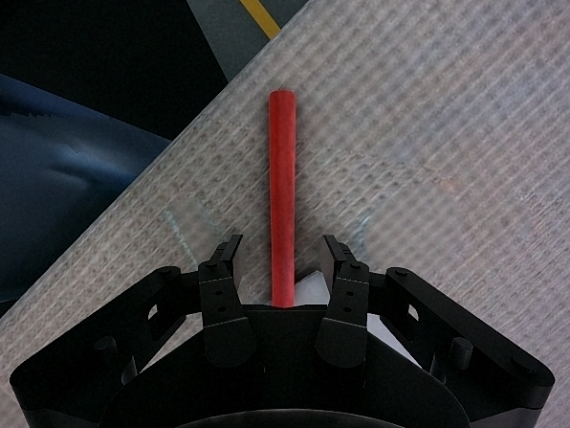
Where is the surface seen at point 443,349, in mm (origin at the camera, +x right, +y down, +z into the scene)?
(50, 43, 80)

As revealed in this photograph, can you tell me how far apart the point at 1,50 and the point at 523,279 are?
0.382 meters

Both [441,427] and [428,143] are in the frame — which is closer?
[441,427]

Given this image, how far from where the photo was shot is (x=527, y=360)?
0.066 meters

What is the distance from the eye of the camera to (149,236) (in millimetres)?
171

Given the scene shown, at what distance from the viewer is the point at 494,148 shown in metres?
0.171

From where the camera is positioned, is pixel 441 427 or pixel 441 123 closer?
pixel 441 427

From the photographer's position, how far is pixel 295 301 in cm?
17.3

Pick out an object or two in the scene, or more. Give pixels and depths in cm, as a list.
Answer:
- red candle (280, 146): 15.3 cm

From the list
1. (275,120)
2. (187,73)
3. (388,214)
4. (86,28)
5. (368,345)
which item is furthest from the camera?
(187,73)

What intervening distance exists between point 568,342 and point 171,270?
280mm

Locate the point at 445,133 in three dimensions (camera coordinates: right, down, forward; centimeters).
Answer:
(10.4, -5.2, 16.9)

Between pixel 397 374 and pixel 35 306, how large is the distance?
0.233m

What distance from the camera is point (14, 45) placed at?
6.69 inches

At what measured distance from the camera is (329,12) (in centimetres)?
15.9

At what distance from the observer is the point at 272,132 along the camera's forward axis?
0.507 feet

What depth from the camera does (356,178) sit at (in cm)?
17.0

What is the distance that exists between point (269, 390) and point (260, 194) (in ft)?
0.402
